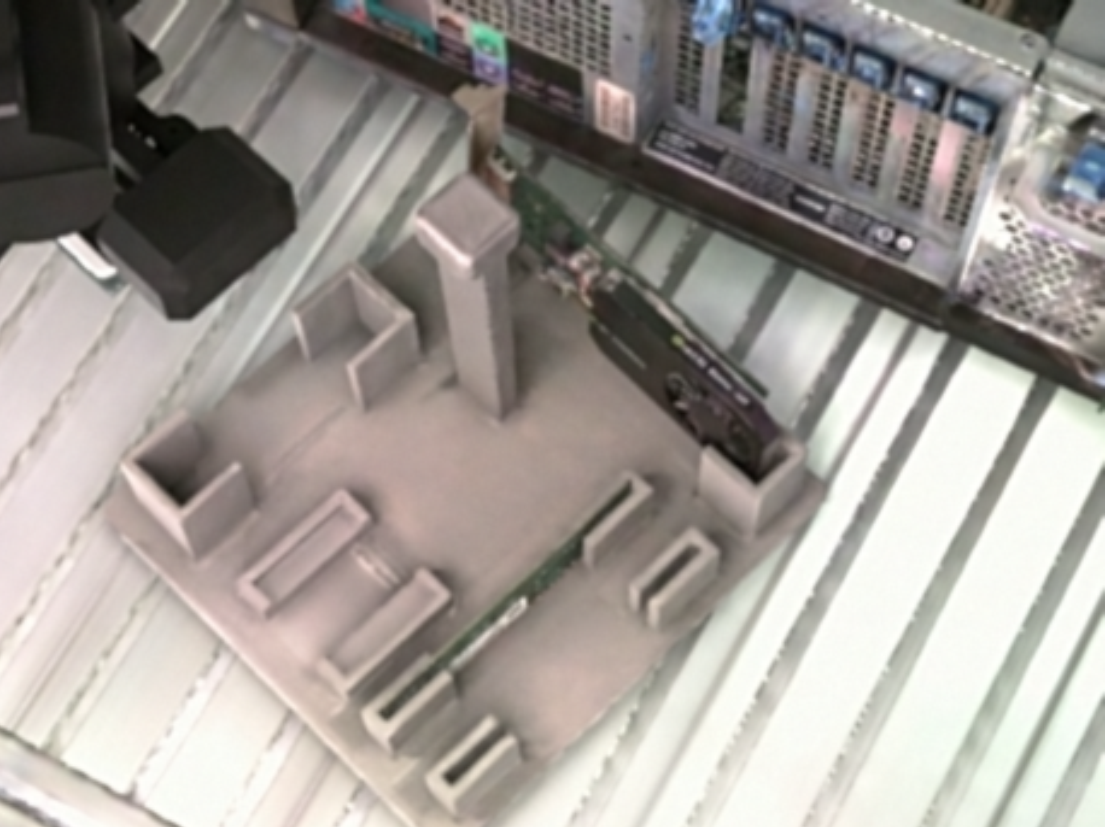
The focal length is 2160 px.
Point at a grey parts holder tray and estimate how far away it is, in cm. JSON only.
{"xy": [314, 454], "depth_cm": 89.0}
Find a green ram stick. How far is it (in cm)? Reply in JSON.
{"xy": [447, 657], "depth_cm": 83.3}
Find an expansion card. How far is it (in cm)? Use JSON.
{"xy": [592, 271], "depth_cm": 84.4}
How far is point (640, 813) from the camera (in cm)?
84.0
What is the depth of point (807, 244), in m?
0.90
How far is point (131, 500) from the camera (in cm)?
88.6
